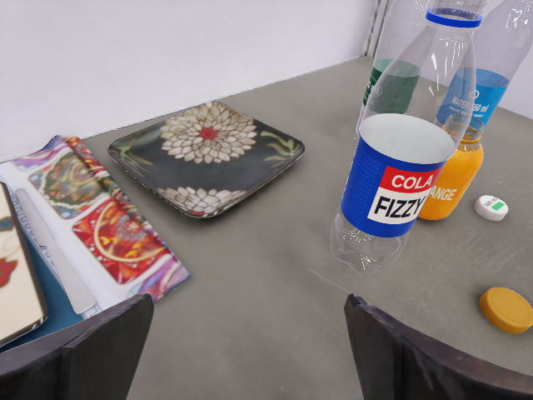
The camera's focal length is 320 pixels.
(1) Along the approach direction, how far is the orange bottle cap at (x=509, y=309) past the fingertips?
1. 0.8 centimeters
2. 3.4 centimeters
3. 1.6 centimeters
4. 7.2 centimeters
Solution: 4.
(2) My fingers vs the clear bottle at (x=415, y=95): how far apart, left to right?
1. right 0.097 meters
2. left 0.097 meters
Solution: 1.
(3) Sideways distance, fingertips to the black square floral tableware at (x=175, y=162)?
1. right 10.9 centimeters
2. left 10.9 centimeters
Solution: 2.
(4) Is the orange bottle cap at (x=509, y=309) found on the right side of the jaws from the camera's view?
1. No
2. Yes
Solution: 2.
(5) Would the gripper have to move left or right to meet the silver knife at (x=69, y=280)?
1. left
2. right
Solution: 1.
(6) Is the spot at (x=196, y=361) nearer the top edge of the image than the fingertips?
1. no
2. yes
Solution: 1.
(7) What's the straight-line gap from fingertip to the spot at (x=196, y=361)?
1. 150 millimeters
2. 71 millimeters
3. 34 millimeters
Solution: 1.
